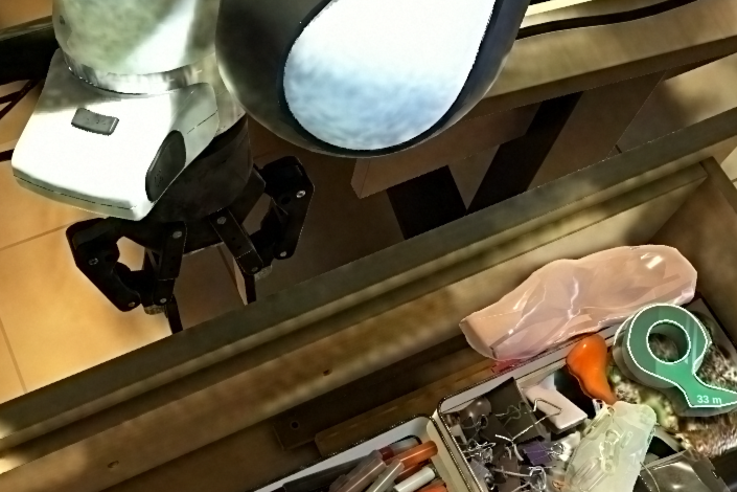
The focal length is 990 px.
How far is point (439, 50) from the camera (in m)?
0.315
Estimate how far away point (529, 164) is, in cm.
105.3
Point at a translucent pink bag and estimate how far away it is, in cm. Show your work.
Position in the image: (557, 307)
Edges: (564, 258), (589, 332)
Apparent size = sqrt((589 - 564)**2 + (332 - 258)**2) = 78 px
Real size ~ 5.7 cm
Depth = focal length * real size / apparent size = 990 * 5.7 / 78 = 72.3 cm
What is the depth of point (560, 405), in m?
0.720
